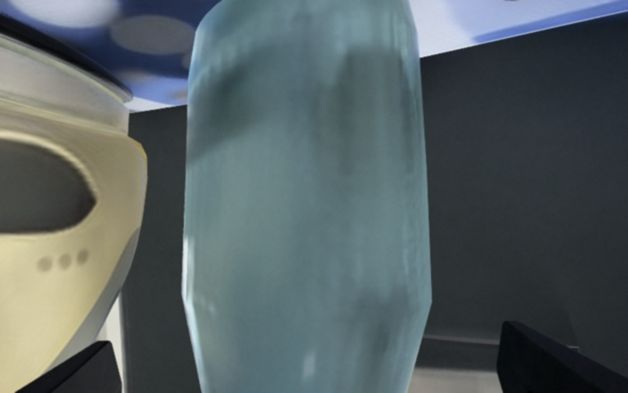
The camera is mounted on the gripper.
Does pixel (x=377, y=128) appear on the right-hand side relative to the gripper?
Yes.
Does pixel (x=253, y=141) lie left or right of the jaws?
left
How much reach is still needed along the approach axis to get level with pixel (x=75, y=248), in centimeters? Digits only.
5.9
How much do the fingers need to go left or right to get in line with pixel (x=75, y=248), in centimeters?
left: 7.4
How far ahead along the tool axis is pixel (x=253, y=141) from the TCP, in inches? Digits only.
0.5
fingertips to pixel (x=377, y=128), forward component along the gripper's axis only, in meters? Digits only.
0.008
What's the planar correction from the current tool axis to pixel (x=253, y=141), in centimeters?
left: 1.1, up: 4.4
